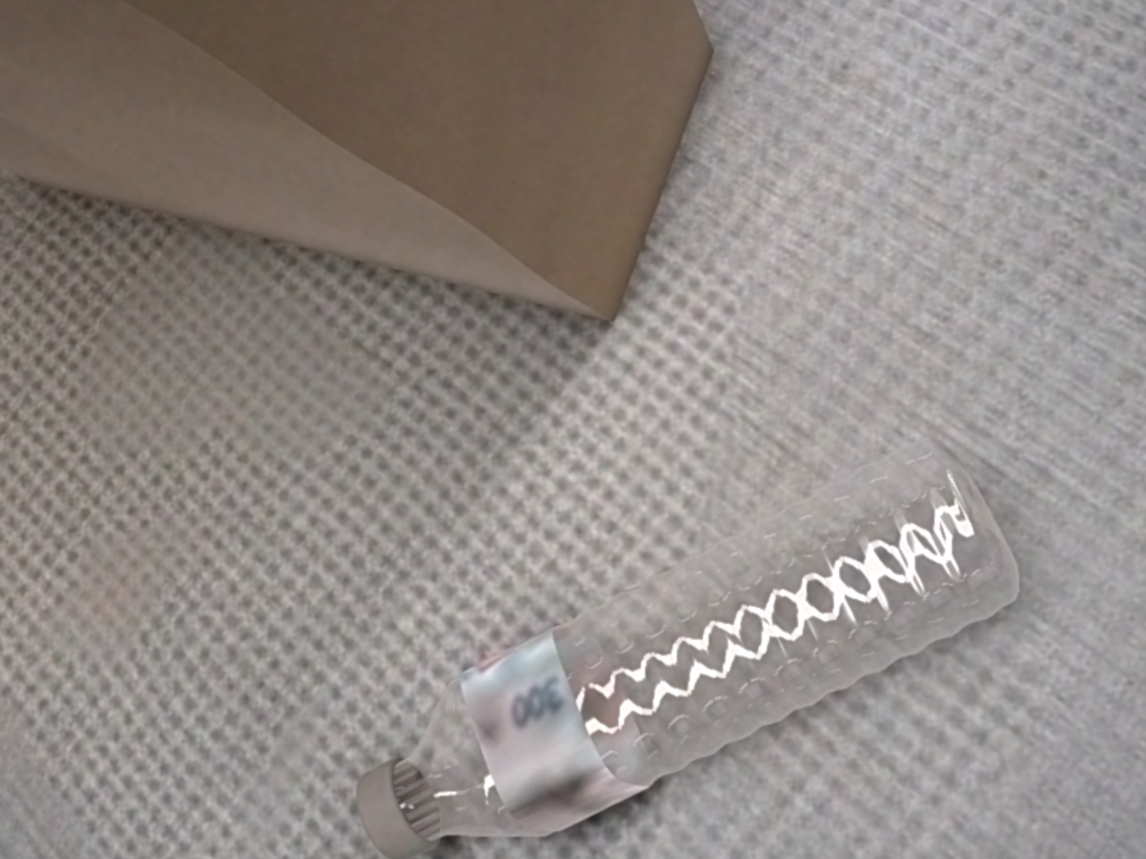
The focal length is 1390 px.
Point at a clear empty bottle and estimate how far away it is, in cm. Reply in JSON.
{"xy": [740, 668], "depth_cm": 38.5}
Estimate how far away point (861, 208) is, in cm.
46.9
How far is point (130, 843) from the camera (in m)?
0.488
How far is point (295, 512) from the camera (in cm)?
50.6
